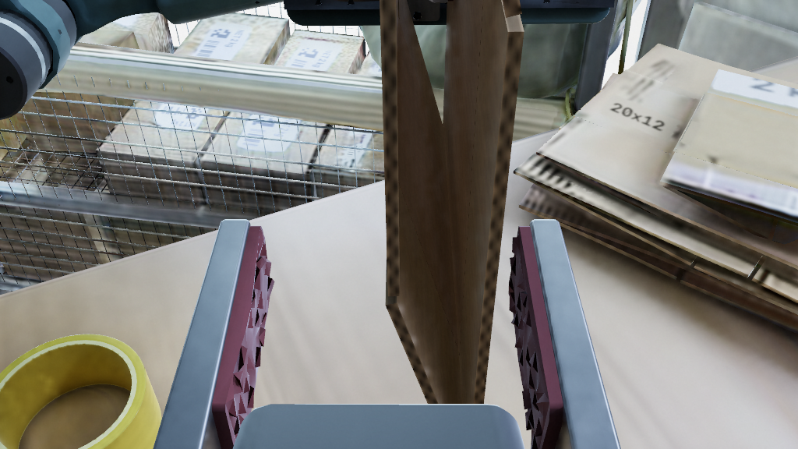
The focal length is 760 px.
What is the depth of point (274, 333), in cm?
51.8
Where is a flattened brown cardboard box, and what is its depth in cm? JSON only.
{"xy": [454, 158], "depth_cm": 28.9}
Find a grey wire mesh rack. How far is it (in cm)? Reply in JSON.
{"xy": [357, 102], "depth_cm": 97.2}
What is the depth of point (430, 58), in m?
0.914
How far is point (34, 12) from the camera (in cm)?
50.9
